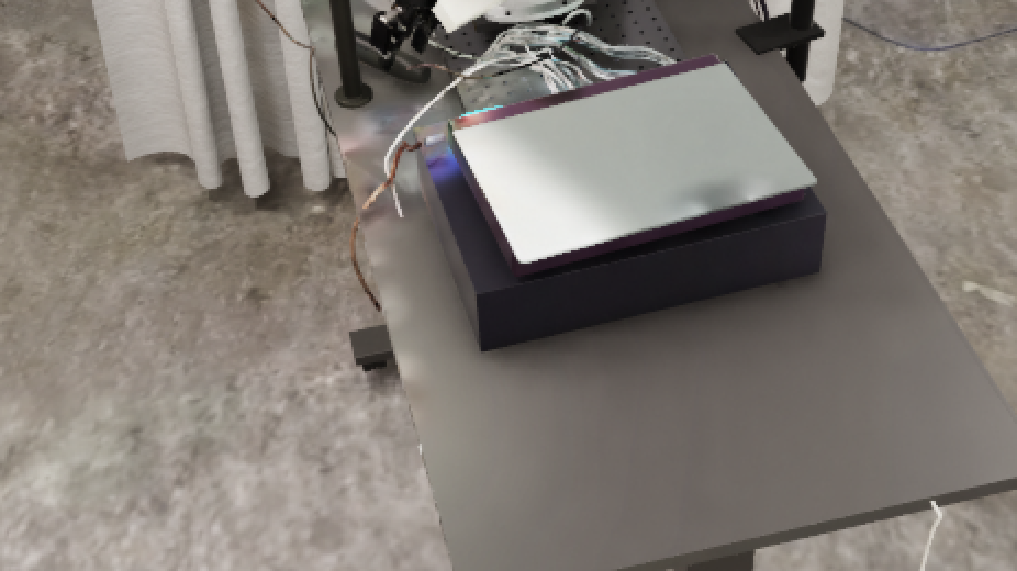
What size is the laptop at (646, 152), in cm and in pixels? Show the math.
Actual size ≈ 34.6 cm
Edge pixels: (476, 199), (768, 120)
Size in pixels = sqrt((768 - 476)^2 + (199 - 120)^2) = 302 px
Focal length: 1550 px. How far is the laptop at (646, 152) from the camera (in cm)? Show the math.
Distance = focal length * actual size / size in pixels = 1550 * 34.6 / 302 = 177.6 cm
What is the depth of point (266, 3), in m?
2.978
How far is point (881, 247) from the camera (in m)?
1.788
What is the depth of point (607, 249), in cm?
167.3
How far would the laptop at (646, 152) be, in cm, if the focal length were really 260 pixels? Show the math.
Distance = focal length * actual size / size in pixels = 260 * 34.6 / 302 = 29.8 cm
